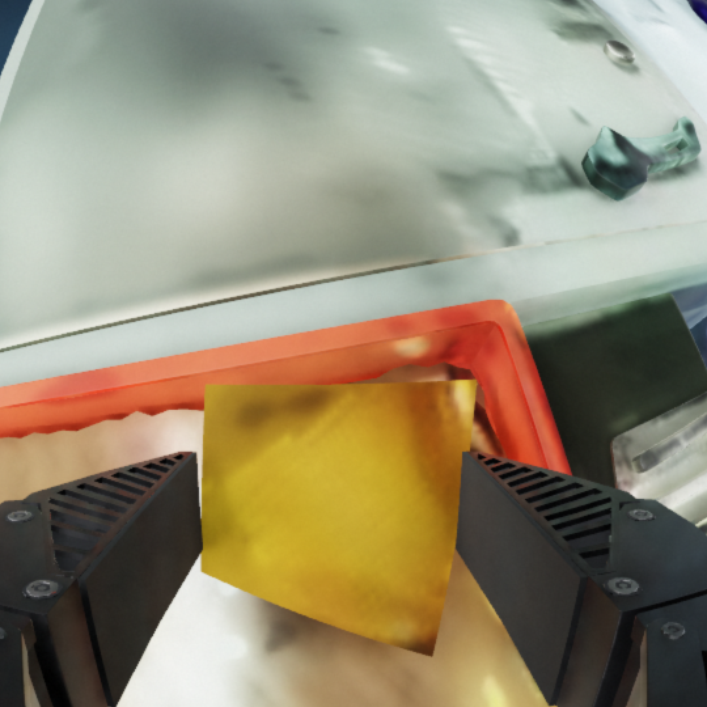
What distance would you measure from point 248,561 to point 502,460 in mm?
69

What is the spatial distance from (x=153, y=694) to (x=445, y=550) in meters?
0.114

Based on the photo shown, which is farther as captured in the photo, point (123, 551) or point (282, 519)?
point (282, 519)

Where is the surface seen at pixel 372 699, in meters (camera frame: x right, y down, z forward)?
(0.008, 0.116, 0.143)

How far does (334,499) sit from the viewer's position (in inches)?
5.09

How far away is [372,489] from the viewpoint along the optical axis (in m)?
0.131

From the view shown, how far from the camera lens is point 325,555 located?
124mm

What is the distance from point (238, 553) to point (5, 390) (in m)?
0.123

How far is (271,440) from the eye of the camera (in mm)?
134

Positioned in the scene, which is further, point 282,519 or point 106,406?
point 106,406

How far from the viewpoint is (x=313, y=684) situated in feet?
0.474

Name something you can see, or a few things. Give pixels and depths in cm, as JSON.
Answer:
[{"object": "flat yellow scrap", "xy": [359, 549], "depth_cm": 12.5}]

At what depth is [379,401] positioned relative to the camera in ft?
0.457

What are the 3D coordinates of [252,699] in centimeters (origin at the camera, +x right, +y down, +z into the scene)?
(-3.2, 11.6, 14.0)

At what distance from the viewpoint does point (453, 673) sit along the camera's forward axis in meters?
0.148

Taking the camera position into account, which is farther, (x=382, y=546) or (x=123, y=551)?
(x=382, y=546)

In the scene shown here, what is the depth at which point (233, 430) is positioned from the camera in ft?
0.440
